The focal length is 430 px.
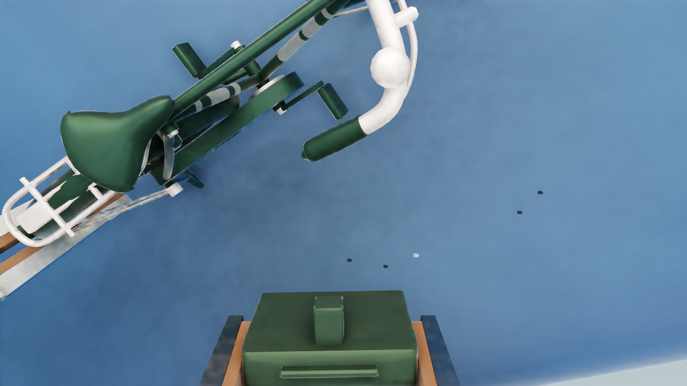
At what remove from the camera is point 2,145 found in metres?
0.186

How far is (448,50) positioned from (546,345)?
14.9 cm

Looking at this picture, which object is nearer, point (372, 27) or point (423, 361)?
point (423, 361)

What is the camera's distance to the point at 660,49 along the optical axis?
6.93 inches

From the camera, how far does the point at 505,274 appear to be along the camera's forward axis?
20.3 centimetres

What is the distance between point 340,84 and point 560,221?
116 millimetres

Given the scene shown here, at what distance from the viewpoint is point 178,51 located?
147mm

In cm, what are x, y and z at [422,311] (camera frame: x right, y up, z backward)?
(3.8, -5.7, -20.9)

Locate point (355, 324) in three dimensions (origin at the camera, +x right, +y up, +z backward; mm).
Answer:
(3, -33, -109)

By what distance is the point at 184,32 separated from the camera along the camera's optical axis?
177mm

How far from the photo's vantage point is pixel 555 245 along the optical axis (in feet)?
0.652

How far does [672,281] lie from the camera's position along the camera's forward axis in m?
0.202

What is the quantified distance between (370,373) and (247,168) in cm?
11.8

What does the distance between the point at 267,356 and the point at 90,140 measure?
0.195ft

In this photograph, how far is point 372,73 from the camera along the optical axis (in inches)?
2.78

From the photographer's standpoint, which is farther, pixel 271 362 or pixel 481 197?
pixel 481 197
